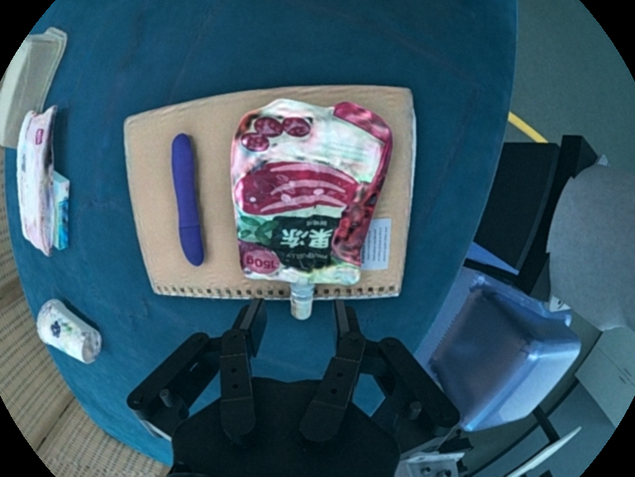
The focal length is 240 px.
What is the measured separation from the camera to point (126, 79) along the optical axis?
138 mm

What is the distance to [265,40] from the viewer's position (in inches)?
5.32

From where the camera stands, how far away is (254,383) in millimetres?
88

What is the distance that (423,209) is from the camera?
0.17 metres

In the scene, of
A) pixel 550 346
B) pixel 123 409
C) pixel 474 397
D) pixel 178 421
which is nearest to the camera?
pixel 178 421

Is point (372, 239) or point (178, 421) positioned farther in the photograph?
point (372, 239)

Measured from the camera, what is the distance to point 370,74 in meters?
0.14

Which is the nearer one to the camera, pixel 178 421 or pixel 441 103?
pixel 178 421

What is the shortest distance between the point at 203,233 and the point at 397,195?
0.14 m

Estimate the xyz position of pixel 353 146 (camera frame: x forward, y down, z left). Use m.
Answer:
(0.121, -0.048, -0.019)

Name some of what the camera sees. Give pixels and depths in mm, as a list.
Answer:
- purple pen (189, 214): 147 mm
- white paper cup (56, 315): 185 mm

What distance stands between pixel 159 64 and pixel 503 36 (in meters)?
0.30

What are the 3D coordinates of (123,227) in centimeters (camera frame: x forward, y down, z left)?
(18.2, -1.1, 18.6)

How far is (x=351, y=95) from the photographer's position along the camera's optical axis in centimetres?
13.5

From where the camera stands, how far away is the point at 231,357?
94 mm

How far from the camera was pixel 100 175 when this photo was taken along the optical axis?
166 millimetres

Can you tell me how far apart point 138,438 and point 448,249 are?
81.5cm

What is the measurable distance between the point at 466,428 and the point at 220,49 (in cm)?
55.9
